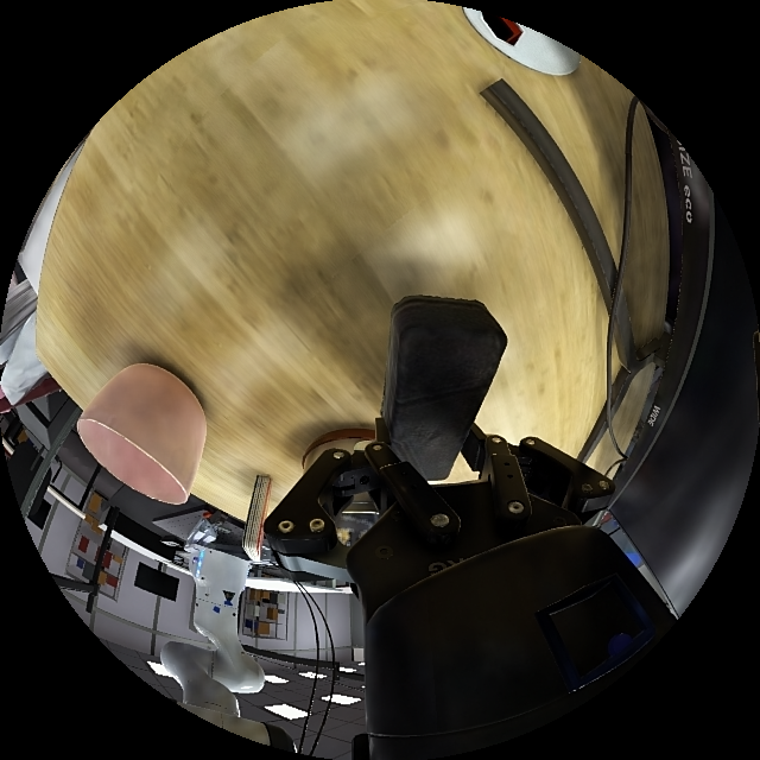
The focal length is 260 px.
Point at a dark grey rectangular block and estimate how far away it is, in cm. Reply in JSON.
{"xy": [439, 365], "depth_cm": 11.1}
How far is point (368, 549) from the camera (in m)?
0.07
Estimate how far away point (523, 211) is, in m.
0.13
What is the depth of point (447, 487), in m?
0.09
